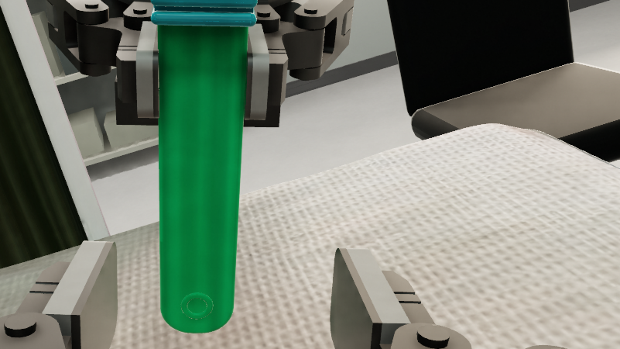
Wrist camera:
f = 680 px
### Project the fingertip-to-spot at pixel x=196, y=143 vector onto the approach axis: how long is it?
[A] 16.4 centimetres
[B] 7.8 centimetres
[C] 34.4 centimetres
B

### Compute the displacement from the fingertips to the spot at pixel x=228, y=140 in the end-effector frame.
Right 0.1 centimetres, up 1.6 centimetres, forward 7.8 centimetres.

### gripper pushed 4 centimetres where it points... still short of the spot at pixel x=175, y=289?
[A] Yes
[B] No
A

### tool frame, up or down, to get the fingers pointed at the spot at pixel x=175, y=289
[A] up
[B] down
B

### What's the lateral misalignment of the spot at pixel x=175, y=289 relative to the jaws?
Left 1.8 centimetres.

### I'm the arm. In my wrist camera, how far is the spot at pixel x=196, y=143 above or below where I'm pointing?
Up 1.5 centimetres.

